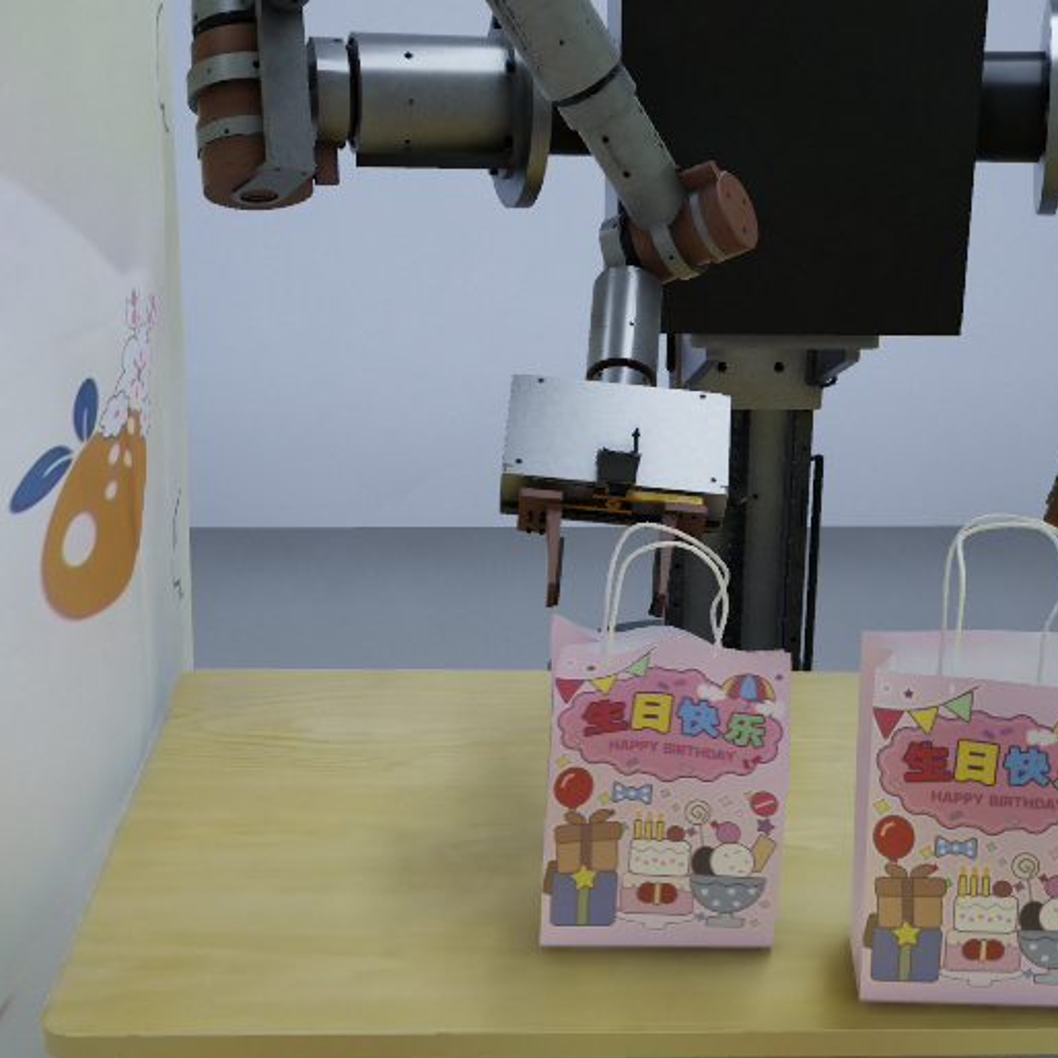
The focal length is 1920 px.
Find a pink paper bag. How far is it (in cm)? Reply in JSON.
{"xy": [713, 723], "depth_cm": 117.4}
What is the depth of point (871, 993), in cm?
117.5
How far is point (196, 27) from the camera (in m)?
1.474
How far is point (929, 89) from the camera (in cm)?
150.7
